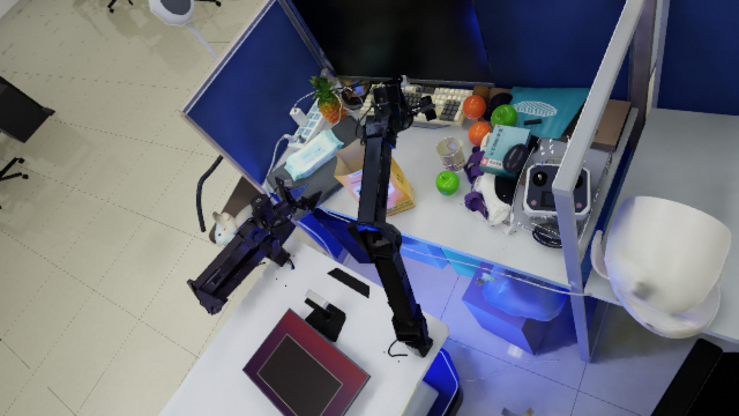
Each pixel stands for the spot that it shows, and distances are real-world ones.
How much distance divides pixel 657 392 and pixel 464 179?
1.009 metres

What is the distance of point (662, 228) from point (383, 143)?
1.826 feet

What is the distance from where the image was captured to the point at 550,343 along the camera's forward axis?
1.790 meters

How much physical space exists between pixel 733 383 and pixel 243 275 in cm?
138.1

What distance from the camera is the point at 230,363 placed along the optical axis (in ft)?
4.742

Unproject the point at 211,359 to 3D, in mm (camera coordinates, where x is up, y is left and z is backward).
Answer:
(-493, 512, -1482)

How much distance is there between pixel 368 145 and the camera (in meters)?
1.003

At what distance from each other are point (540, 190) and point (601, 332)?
0.847 m

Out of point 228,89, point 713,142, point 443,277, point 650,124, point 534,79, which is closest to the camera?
point 713,142

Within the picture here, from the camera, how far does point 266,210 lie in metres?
1.413

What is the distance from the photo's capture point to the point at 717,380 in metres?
1.165

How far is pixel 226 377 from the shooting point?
4.671 ft

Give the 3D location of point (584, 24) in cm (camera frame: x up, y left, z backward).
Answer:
(48.1, -56.6, -119.9)

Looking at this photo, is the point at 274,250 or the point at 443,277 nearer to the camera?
the point at 274,250

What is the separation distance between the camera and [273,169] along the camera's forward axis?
6.097 feet

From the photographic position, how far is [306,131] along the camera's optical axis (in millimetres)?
1853

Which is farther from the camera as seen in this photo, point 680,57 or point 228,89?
point 228,89
